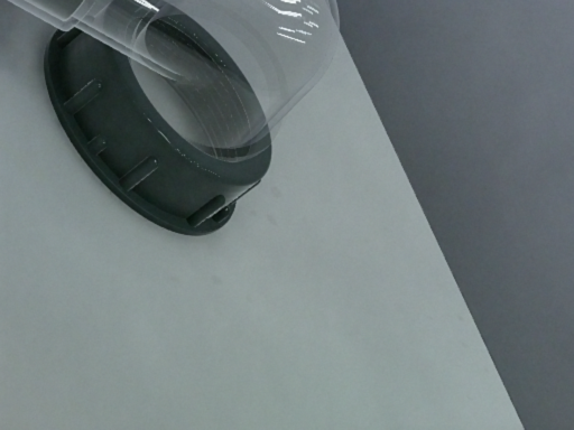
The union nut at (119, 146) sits 48.6 cm from the camera.
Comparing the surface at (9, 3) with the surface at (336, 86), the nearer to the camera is the surface at (9, 3).
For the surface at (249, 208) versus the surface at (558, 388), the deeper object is the surface at (558, 388).
